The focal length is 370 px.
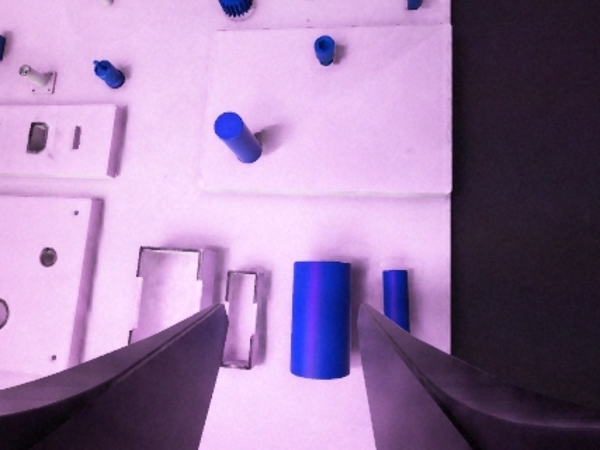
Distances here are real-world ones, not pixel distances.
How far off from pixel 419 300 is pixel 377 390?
0.13 m

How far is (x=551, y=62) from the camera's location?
226 millimetres

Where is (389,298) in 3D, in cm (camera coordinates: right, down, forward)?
(5.0, 4.0, 20.1)

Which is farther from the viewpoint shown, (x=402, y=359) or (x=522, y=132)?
(x=522, y=132)

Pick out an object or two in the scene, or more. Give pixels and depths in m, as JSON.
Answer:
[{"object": "blue cylinder peg", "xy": [239, 137], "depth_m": 0.192}, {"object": "large blue cylinder", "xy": [318, 310], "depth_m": 0.186}, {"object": "small blue fastener", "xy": [319, 45], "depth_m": 0.217}, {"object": "blue short peg", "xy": [108, 69], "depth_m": 0.251}]

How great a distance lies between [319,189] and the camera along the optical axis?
0.22 metres

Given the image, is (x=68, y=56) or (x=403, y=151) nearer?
(x=403, y=151)

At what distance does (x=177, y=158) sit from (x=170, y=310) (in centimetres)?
9.9

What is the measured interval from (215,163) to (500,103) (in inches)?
7.17

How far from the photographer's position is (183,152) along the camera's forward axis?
248mm

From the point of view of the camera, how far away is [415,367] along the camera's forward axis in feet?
0.21

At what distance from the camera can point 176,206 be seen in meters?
0.24

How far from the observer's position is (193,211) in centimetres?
24.0

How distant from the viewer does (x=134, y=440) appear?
67 mm

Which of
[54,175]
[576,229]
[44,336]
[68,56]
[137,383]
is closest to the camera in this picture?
[137,383]

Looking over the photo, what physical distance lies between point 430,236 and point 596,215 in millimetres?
97

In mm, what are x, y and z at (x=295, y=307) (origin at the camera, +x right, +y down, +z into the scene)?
(-2, 43, 194)

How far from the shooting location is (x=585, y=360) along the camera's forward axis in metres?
0.20
